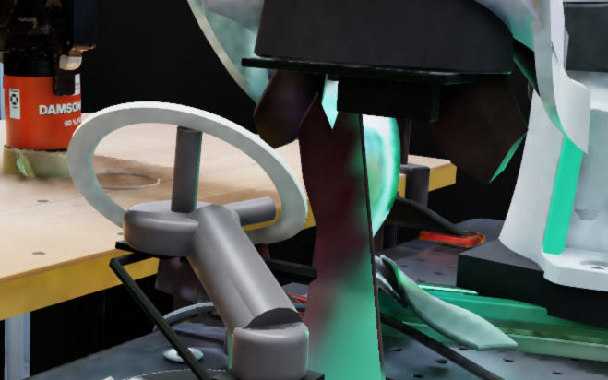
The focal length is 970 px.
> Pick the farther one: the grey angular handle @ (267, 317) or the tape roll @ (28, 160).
the tape roll
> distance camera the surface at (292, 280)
0.400 m
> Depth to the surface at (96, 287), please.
0.657 m
